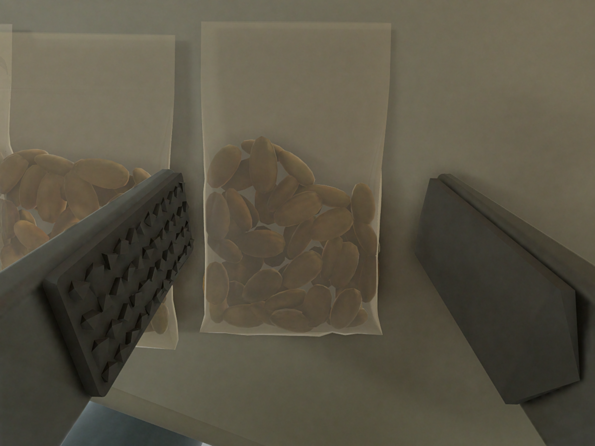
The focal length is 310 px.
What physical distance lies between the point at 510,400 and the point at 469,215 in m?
0.034

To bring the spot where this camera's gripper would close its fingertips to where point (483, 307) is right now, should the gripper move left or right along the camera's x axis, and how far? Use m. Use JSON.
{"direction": "right", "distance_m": 0.033}

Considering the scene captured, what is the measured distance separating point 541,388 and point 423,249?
1.80 inches

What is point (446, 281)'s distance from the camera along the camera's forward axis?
0.075 m

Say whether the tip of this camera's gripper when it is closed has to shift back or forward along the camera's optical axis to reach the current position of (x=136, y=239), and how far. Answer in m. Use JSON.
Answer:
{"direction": "back", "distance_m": 0.031}

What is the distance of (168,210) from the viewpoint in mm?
78

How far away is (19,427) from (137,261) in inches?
1.15

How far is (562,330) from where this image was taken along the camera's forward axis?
0.043 metres

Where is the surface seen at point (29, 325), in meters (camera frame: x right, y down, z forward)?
(-0.035, 0.013, 0.040)

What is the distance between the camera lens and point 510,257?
0.171 ft

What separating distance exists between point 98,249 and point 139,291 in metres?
0.015

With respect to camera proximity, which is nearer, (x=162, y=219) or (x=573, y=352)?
(x=573, y=352)

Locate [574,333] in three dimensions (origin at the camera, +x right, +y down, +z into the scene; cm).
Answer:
(3.7, 1.5, 4.2)

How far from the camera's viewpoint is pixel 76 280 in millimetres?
46

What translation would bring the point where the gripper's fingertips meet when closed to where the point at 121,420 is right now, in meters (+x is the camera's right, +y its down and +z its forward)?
(-0.207, 0.232, 0.273)

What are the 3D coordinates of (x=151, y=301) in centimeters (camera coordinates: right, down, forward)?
(-3.2, 1.7, 6.8)

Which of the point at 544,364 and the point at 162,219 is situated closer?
the point at 544,364

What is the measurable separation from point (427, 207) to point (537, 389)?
0.160ft

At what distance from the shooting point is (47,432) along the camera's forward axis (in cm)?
4.4

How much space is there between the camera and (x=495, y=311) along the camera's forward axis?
56 mm

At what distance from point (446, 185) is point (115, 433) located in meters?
0.432

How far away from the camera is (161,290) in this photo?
7.2 cm

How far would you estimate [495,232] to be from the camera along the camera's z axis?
0.187ft

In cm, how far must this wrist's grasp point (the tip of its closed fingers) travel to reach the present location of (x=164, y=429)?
42.1
